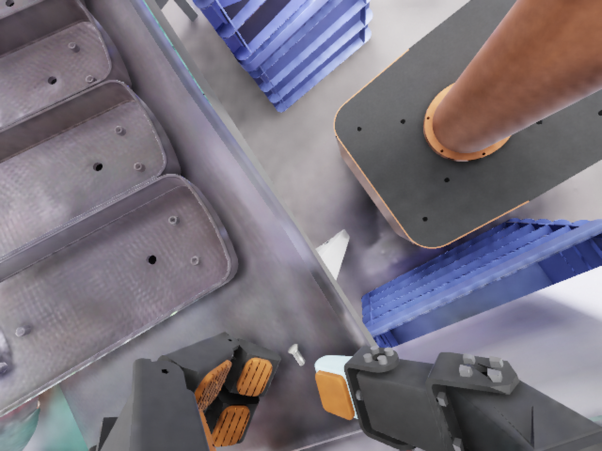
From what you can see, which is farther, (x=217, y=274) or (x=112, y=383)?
(x=112, y=383)

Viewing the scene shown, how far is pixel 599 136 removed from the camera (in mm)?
466

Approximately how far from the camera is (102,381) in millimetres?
181

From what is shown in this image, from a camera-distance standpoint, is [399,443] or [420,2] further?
[420,2]

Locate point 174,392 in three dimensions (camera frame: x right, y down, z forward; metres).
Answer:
(-0.038, 0.050, 0.065)

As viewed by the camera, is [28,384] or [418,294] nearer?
[28,384]

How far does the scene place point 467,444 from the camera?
0.075m

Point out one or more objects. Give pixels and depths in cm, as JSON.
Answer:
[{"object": "blue crate", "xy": [328, 45], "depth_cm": 76.0}, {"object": "dark grey tray", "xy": [45, 149], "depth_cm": 14.4}]

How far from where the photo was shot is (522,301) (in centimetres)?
16.0

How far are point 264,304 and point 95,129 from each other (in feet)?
0.543

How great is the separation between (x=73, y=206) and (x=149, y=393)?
0.471 ft

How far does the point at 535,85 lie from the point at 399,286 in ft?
2.095

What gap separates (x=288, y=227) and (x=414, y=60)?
657 mm

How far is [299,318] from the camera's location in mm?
134

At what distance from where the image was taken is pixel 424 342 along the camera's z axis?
0.175 meters

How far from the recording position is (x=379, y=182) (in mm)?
582

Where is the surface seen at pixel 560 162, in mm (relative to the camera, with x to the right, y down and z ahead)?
(582, -143, 485)

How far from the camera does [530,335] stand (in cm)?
13.2
